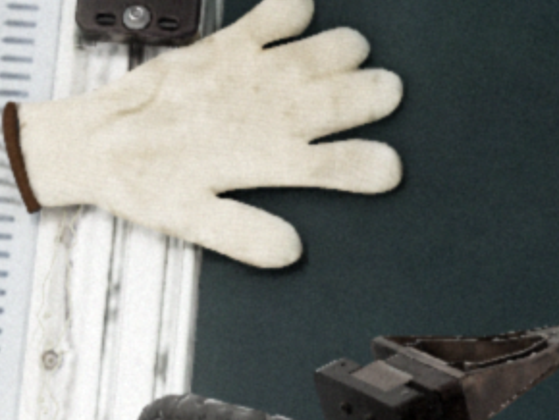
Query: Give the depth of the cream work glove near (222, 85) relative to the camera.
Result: Approx. 6.1 feet.
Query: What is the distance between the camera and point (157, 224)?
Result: Approx. 5.9 feet.
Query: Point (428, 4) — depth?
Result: Approx. 6.2 feet.
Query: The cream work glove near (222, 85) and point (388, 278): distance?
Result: Approx. 0.5 feet.
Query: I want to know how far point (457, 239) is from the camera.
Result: Approx. 6.0 feet.
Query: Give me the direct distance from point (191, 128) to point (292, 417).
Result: Approx. 0.6 feet.
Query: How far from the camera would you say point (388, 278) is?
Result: Approx. 5.9 feet.
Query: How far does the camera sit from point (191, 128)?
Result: Approx. 6.0 feet.
